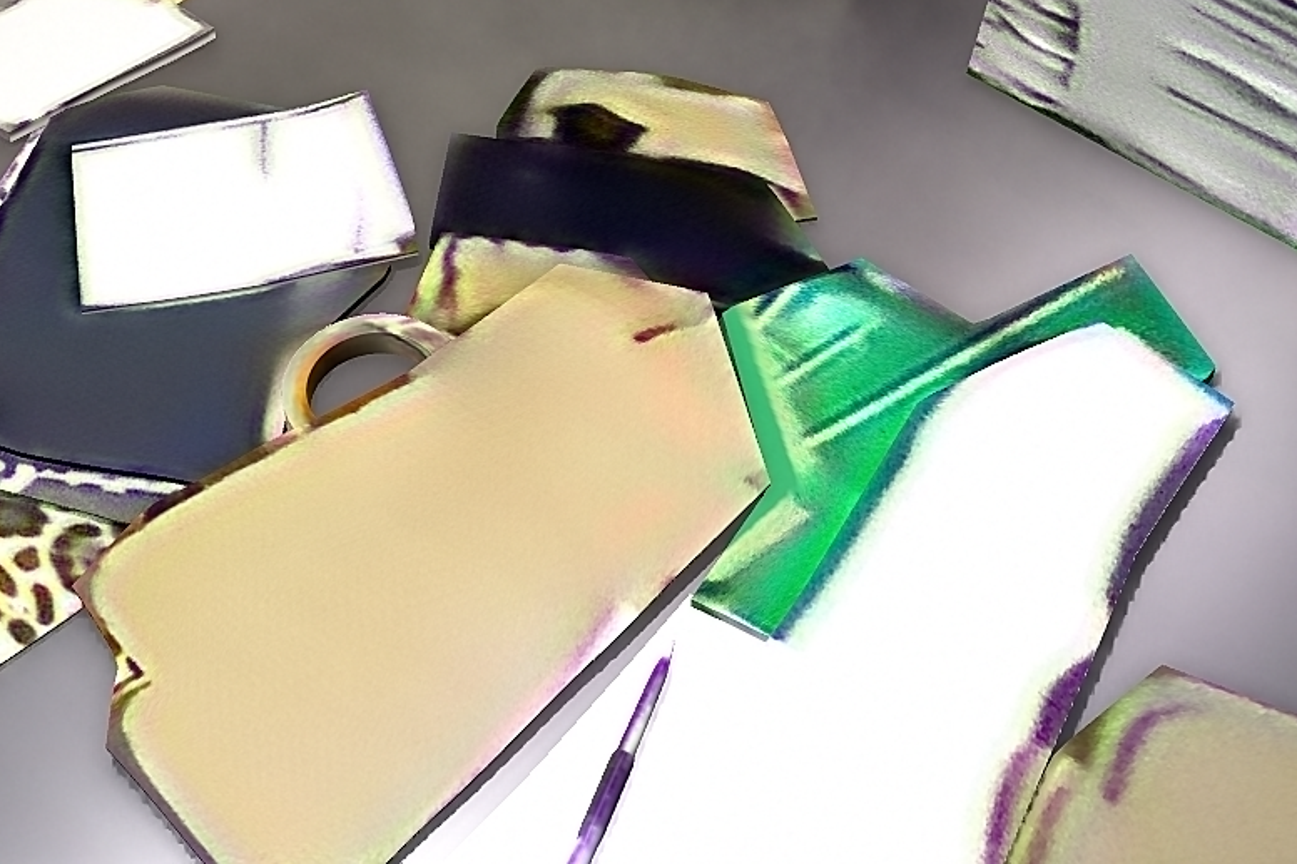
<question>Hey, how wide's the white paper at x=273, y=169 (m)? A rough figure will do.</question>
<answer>0.14 metres.</answer>
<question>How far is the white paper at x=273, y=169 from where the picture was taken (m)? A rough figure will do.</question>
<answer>1.05 metres.</answer>
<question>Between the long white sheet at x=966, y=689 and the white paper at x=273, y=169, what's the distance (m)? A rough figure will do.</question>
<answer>0.38 metres.</answer>
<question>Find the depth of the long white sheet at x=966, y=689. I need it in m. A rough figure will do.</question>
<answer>0.87 metres.</answer>
